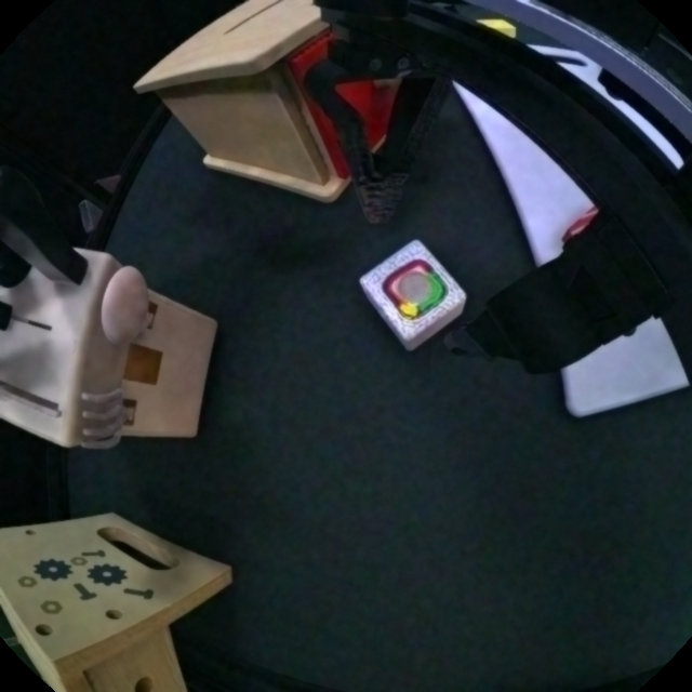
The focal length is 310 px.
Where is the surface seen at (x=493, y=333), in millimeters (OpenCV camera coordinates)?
(38, -3, 75)

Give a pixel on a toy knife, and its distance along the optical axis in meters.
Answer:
[28, 231], 0.042 meters

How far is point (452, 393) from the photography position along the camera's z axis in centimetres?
14.3

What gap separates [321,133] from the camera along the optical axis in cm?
13.9

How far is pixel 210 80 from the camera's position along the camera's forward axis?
0.115 meters

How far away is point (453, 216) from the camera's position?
0.536 feet

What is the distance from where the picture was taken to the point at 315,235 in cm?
18.3

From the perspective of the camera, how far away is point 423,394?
14.7 centimetres

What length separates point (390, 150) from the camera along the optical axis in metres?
0.116

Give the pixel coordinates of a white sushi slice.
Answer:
[426,294]

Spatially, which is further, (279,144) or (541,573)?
(279,144)

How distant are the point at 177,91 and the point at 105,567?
29.3cm

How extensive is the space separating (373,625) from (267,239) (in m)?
0.244

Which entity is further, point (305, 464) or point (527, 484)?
point (305, 464)

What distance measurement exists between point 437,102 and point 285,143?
9.4 centimetres

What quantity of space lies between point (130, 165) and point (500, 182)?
0.384 metres

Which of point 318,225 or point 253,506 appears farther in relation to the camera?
point 318,225

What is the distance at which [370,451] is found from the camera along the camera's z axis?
0.483ft

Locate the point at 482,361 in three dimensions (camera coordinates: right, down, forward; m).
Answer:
(0.067, 0.008, 0.143)
